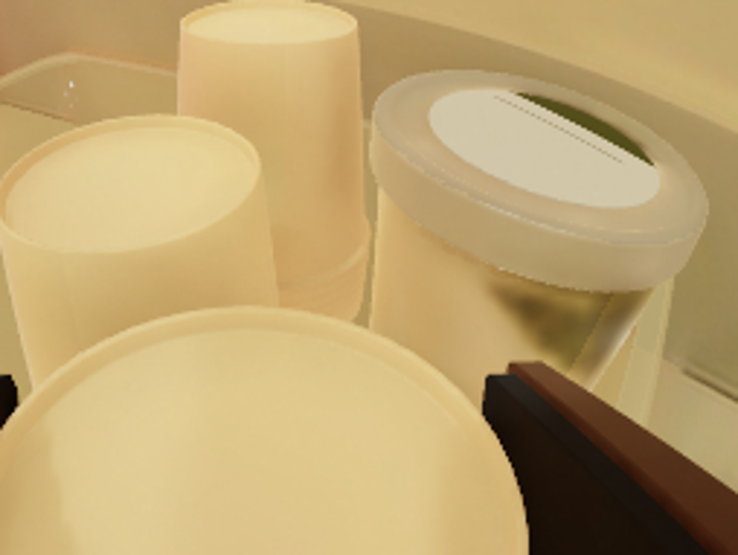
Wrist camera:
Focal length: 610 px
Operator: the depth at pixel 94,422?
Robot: 5.5 cm
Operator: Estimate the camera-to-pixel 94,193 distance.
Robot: 10.5 cm
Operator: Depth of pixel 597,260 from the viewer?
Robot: 11.9 cm
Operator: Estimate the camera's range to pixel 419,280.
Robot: 14.7 cm
